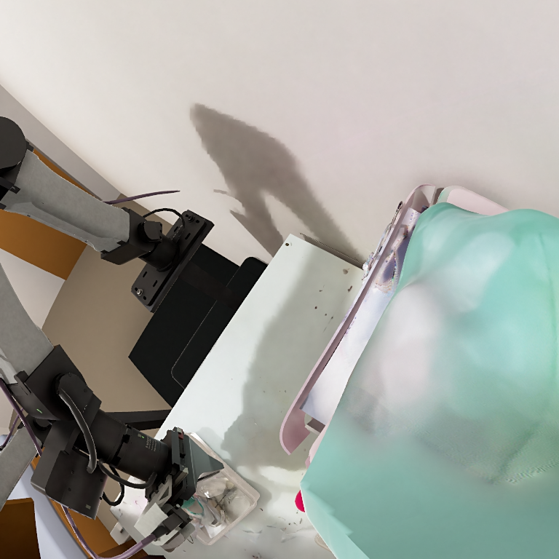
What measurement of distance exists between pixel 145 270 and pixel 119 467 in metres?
0.380

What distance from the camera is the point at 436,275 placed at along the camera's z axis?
114mm

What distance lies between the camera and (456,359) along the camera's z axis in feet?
0.278

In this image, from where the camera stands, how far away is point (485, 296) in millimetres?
94

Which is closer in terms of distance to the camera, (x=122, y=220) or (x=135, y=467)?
(x=135, y=467)

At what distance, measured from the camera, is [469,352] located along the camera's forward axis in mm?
83

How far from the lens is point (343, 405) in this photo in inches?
4.38

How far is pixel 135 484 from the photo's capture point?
0.179 meters

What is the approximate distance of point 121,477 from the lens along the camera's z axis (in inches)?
50.54

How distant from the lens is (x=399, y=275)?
0.157 metres

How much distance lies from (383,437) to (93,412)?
259 mm

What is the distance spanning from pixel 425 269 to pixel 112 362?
2.004 metres

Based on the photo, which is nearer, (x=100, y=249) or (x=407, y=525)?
(x=407, y=525)

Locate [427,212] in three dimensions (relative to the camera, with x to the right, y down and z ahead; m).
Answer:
(0.091, -0.041, 0.149)

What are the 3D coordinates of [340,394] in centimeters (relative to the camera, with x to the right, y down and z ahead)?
(3.5, 6.5, 14.4)

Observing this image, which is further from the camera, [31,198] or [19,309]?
[31,198]

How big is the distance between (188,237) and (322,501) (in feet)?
1.619
